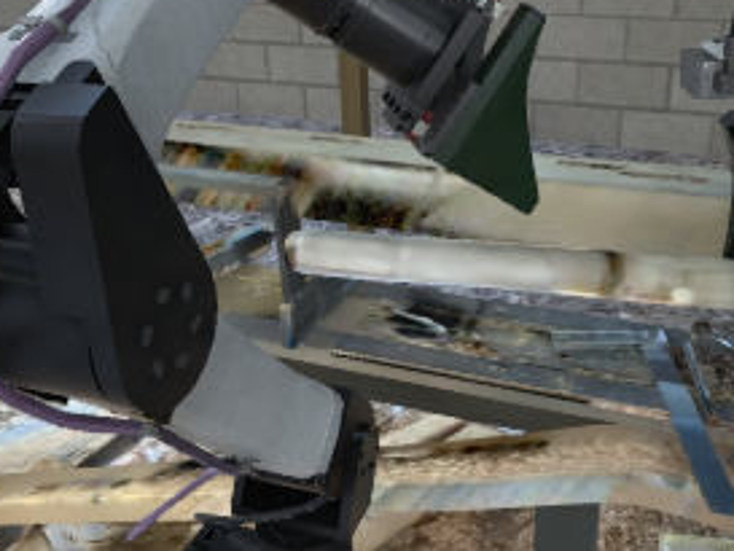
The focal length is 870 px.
How far into the scene is the flat metal bar @ (662,361), counting from the camera? 33.6 inches.
From this vantage point, how far off is the long scorched rod @ (571,278)? 22.2 inches.
Pixel (323,264) and pixel (447,176): which of them is farther from the lens? Pixel (447,176).
Give the depth of pixel (549,466) relative to the camera. 32.3 inches.
Give the range difference of pixel (168,490) relative to pixel (695,393). 9.4 inches.
Given pixel (606,412) and pixel (490,111), return the one closer to the camera. Pixel (490,111).
